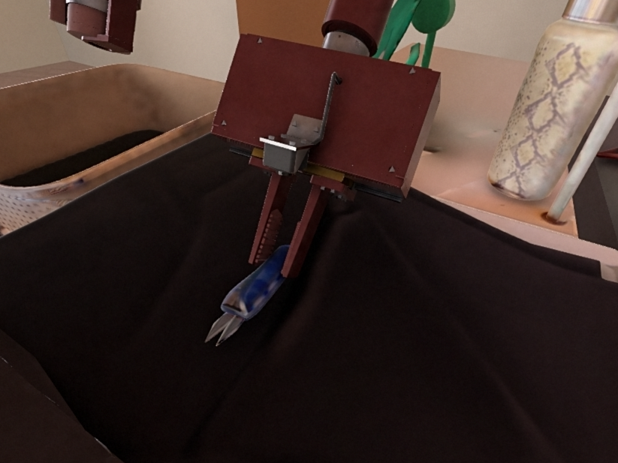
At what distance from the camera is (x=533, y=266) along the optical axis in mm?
321

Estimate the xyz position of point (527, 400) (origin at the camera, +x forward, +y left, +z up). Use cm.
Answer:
(21.4, -15.0, -11.6)

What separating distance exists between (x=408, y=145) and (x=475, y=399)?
178 mm

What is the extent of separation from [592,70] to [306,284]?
0.365 m

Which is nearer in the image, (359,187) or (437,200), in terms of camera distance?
(359,187)

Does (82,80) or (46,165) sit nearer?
(46,165)

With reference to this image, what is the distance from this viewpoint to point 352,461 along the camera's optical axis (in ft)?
0.617

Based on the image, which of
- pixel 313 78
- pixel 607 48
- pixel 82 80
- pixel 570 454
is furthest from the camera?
pixel 82 80

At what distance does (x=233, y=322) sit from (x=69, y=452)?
106 millimetres

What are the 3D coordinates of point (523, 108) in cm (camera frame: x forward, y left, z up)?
(39.9, -25.9, 14.5)

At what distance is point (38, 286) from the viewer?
0.298 metres

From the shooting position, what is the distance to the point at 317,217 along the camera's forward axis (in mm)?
279

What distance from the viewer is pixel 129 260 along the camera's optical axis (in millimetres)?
322

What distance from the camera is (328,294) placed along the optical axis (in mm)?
291

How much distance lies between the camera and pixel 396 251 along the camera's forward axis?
1.102 ft

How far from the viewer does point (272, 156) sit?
239 millimetres

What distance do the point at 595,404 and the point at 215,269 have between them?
30.8cm
